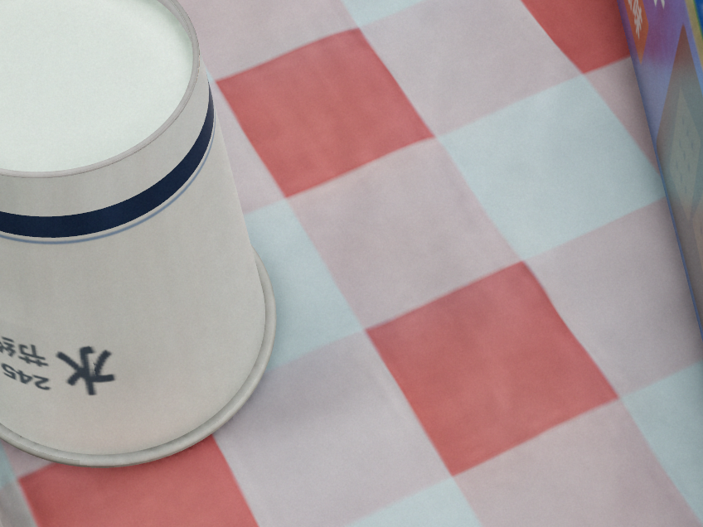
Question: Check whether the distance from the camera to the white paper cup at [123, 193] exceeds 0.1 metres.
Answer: yes

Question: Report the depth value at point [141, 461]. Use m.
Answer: In camera coordinates, point [141, 461] has a depth of 0.348 metres.

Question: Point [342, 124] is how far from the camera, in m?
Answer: The scene depth at point [342, 124] is 0.401 metres.

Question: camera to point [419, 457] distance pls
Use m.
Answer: From the lens, point [419, 457] is about 0.349 metres away.

